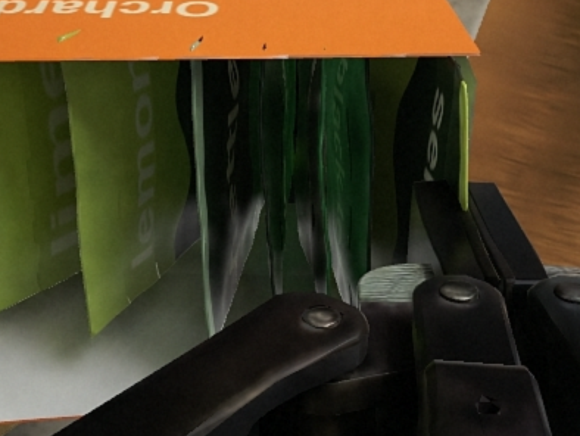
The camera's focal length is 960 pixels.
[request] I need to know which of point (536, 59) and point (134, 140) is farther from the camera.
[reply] Point (536, 59)
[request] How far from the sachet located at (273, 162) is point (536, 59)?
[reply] About 113.1 cm
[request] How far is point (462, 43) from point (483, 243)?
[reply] About 4.0 cm
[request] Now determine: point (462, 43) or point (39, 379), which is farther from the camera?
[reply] Point (39, 379)
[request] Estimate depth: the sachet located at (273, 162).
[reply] About 18.0 cm
